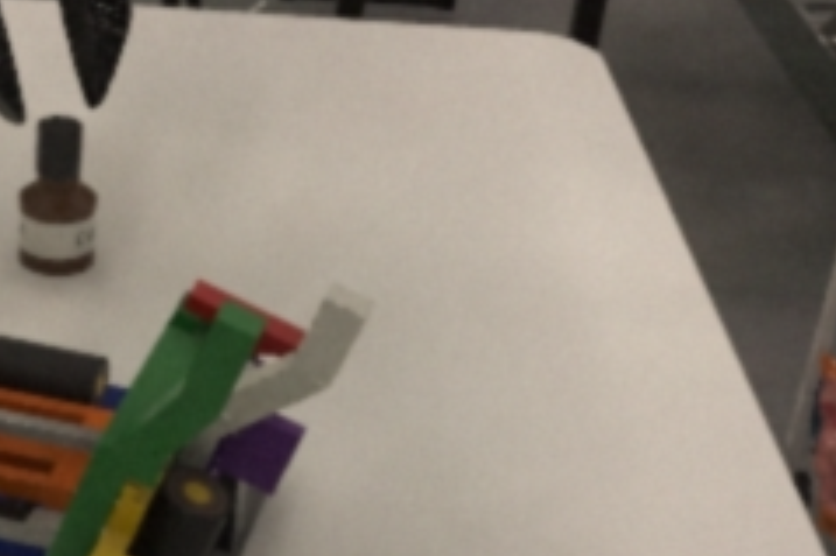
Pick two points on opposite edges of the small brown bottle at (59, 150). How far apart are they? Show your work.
True size: about 3.3 cm
Edge pixels: (59, 115), (59, 181)
Size in pixels = 181 - 115 = 66 px
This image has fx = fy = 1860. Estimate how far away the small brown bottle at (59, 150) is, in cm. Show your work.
Depth = focal length * true size / size in pixels = 1860 * 3.3 / 66 = 93.0 cm
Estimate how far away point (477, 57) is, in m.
1.26
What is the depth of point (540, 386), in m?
0.89
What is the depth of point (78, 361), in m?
0.78
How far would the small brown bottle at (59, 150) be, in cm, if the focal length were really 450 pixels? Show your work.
Depth = focal length * true size / size in pixels = 450 * 3.3 / 66 = 22.5 cm
